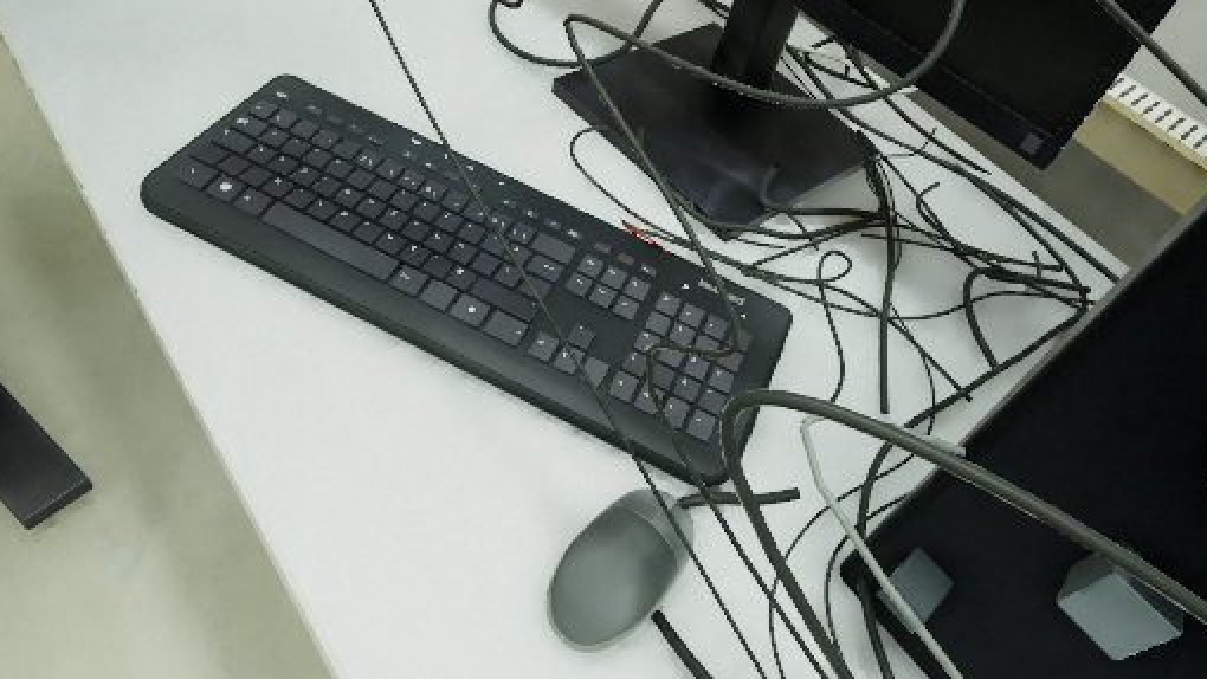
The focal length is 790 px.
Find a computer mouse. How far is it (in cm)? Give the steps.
Location: (614, 599)
Endpoints: (577, 536), (652, 611)
Size in the image = sqrt((652 - 577)**2 + (611 - 536)**2) = 106 px
Actual size ~ 5.6 cm
Depth = focal length * actual size / size in the image = 790 * 5.6 / 106 = 41.7 cm
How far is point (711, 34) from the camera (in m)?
0.878
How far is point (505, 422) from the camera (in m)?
0.509
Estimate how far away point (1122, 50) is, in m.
0.470
